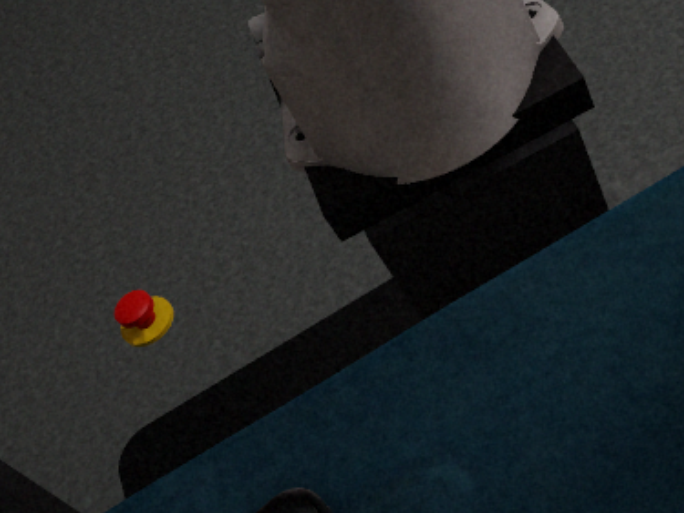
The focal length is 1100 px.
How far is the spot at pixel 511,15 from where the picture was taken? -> around 616mm
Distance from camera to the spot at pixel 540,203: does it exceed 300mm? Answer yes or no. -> yes
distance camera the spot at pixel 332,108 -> around 616mm
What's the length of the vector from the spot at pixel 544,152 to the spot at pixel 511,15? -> around 82mm
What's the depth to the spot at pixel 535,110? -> around 625mm
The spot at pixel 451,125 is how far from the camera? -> around 609mm
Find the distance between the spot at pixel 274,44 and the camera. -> around 607mm
